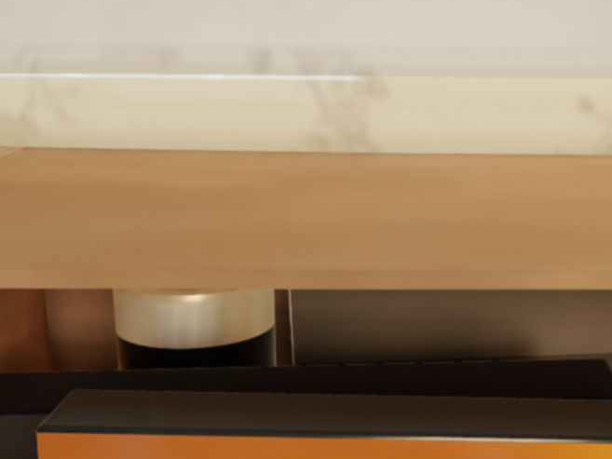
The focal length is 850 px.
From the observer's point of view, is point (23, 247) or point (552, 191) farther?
point (552, 191)

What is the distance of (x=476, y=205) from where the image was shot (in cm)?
14.5

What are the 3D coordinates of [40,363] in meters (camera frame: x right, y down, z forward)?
(-0.064, 0.033, 0.214)

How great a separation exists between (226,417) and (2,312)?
4.54 inches

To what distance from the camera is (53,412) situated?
0.09 m

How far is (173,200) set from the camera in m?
0.15

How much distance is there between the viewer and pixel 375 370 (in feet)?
0.47

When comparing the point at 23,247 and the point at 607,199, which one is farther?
the point at 607,199

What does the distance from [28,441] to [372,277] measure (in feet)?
0.22

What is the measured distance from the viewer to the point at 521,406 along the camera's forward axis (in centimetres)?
9.4

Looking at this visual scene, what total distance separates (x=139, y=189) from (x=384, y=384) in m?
0.06

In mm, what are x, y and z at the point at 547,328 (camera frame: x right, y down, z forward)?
(53, 22, 184)

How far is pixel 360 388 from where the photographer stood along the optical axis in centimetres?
13.9

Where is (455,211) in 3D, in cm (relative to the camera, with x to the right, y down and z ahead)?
(2.5, -0.3, 14.0)

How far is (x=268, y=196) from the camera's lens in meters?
0.15

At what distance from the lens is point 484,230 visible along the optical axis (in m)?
0.13

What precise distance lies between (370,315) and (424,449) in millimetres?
98

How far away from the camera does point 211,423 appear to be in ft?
0.30

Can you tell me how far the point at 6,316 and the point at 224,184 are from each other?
0.06 m
